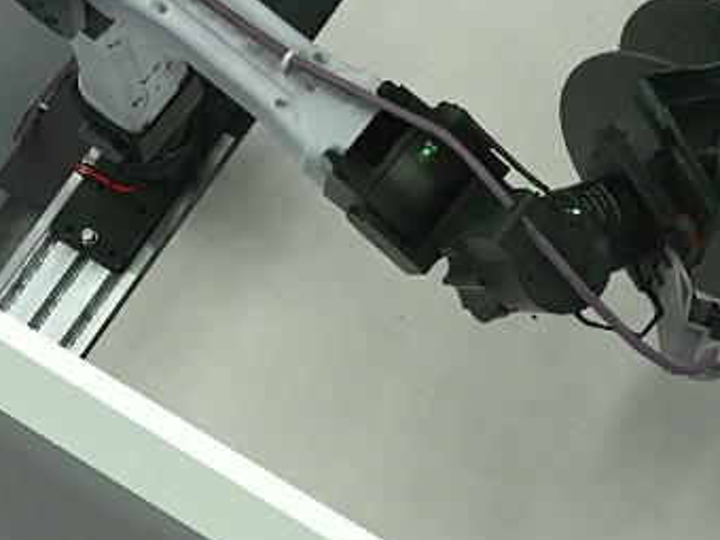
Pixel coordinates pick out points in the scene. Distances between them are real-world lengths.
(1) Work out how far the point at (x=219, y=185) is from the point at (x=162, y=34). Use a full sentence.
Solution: The segment joining the point at (x=219, y=185) and the point at (x=162, y=34) has a length of 0.42 meters.
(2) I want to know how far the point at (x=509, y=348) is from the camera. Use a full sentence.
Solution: From the lens, the point at (x=509, y=348) is about 1.61 meters away.
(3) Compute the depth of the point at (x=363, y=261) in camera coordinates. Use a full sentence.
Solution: The depth of the point at (x=363, y=261) is 1.66 meters.
